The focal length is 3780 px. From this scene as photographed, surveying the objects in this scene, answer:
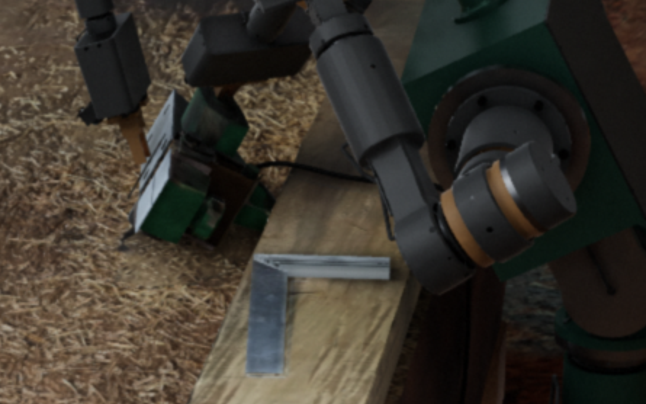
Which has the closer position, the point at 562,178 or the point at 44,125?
the point at 562,178

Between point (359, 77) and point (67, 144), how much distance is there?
1026 mm

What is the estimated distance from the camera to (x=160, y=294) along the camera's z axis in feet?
13.93

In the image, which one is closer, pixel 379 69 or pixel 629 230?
pixel 379 69

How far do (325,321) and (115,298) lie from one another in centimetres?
33.0

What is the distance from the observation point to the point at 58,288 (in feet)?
13.97

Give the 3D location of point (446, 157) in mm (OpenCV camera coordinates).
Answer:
(127, -45, 3883)

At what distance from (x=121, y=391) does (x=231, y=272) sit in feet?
1.19

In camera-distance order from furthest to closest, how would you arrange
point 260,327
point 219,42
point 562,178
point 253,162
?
1. point 253,162
2. point 219,42
3. point 260,327
4. point 562,178

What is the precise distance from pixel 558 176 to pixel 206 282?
703mm

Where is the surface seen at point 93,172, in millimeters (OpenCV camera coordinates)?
(-281, -36, 4626)

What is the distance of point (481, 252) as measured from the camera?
12.042 ft

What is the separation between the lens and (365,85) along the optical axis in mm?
3751

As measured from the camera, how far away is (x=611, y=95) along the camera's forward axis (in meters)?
4.03

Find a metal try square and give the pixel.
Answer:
(275, 287)

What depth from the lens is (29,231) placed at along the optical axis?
14.481ft

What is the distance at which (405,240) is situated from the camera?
12.087 ft

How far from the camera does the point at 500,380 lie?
595.4 cm
